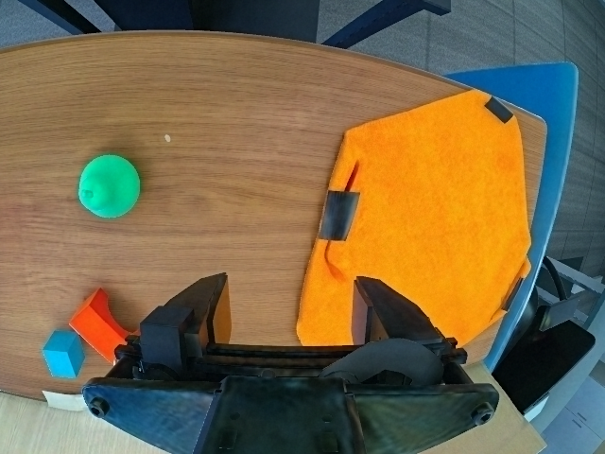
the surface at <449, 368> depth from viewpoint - 7.1 cm
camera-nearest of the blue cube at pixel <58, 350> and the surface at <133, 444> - the blue cube at pixel <58, 350>
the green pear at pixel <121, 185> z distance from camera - 16.6 cm
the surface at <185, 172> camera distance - 20.7 cm
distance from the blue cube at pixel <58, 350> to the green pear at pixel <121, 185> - 15.5 cm
